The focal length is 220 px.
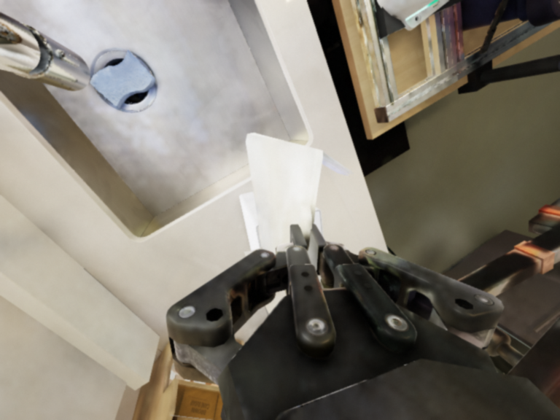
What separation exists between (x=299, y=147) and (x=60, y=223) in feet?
1.490

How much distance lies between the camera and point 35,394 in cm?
27.8

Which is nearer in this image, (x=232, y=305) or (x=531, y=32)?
(x=232, y=305)

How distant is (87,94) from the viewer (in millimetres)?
475

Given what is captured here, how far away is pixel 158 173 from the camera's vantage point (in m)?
0.557

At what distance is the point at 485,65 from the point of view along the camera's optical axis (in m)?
0.595

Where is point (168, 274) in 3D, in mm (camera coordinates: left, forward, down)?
(233, 468, 135)

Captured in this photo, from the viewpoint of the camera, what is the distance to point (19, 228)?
34.7cm

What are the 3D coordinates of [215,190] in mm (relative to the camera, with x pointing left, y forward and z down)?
(150, 518, -45)

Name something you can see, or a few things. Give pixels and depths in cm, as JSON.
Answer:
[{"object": "faucet spout", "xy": [50, 61], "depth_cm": 13.5}, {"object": "blue sponge", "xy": [137, 80], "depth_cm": 48.3}, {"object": "paper towel", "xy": [281, 189], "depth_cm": 18.8}]

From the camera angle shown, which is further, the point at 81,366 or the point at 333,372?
the point at 81,366

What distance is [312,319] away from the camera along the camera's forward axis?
0.071m

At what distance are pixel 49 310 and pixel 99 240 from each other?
0.405ft

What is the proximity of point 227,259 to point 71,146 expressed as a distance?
36.7 cm

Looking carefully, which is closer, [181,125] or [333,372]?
[333,372]

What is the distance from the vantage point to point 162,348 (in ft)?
1.693

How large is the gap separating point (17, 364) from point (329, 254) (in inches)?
16.59

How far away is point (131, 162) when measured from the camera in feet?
1.751
